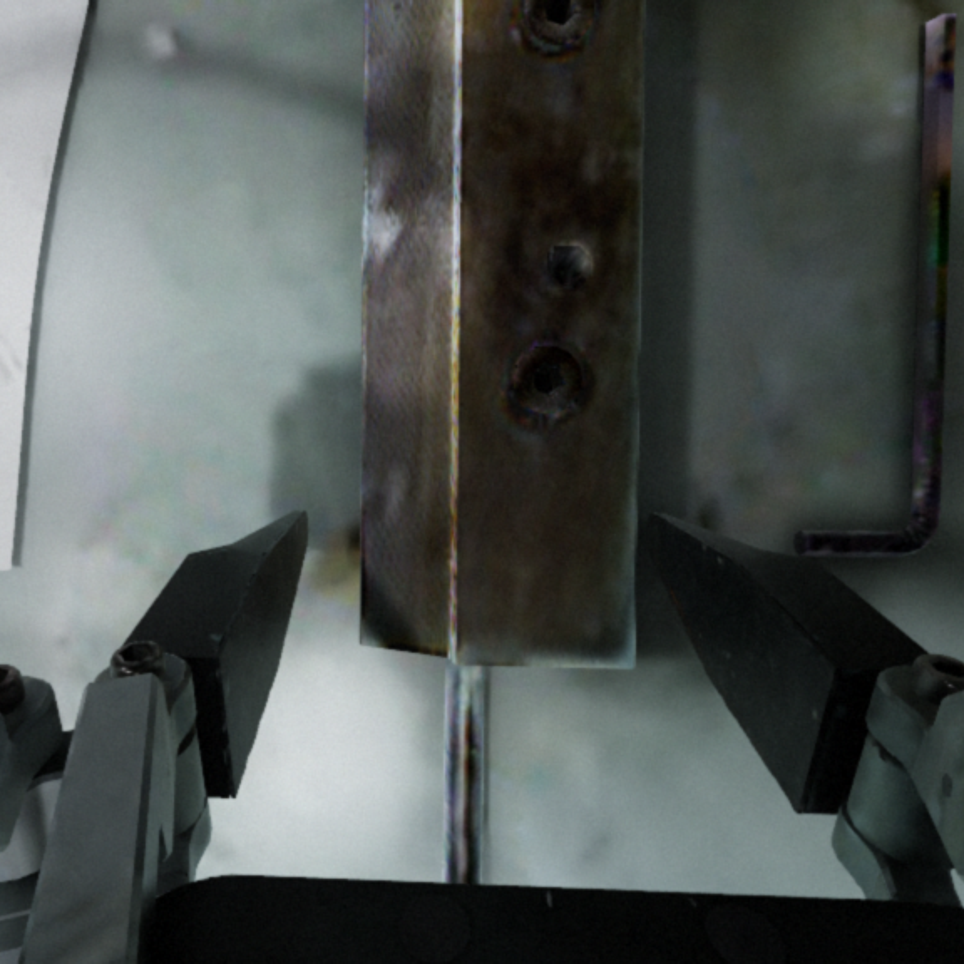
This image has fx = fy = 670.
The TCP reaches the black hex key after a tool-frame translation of 9.3 cm right, 1.2 cm up and 1.0 cm forward.
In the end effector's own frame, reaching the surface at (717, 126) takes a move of 5.1 cm right, 7.6 cm up and 3.8 cm forward.
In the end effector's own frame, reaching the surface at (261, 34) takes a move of 4.7 cm left, 9.5 cm up and 4.5 cm forward.
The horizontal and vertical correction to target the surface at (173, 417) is 6.6 cm left and 1.6 cm up.
